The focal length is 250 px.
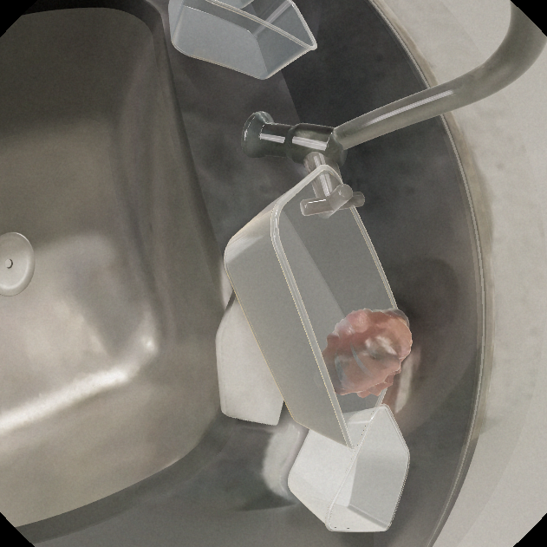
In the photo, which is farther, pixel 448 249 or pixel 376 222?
pixel 376 222

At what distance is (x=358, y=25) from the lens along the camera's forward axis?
0.117m

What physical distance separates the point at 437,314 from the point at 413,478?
8.29 inches

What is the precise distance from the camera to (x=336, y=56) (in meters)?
0.143

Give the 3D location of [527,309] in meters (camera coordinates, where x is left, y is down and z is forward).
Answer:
(-0.182, 0.026, 0.111)

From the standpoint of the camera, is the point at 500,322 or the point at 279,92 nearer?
the point at 500,322

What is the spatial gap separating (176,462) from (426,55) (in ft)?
1.106

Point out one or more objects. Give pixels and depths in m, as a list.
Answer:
- white container (353, 477): 0.202 m

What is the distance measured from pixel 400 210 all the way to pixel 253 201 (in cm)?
10.0

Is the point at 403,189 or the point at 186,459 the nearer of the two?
the point at 186,459

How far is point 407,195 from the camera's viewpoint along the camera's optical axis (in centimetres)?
14.6

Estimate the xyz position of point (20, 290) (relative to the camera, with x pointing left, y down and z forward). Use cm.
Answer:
(29.5, 2.0, 18.3)

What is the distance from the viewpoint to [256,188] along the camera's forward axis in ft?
0.508

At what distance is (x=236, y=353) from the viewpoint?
0.128 meters

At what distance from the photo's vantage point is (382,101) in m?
0.134

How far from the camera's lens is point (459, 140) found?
0.399 feet

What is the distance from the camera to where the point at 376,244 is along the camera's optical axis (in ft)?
0.573

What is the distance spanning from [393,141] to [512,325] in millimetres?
161
